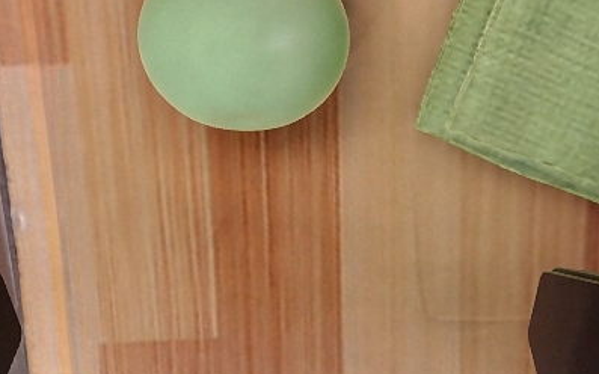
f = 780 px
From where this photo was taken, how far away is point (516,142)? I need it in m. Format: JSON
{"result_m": 0.174}
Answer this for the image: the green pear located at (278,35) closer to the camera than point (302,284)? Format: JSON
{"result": true}
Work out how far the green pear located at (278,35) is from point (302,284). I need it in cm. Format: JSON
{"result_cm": 7.5}
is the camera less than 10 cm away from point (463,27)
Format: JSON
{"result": false}
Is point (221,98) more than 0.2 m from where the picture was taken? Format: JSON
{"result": false}
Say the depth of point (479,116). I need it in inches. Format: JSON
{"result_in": 6.8}
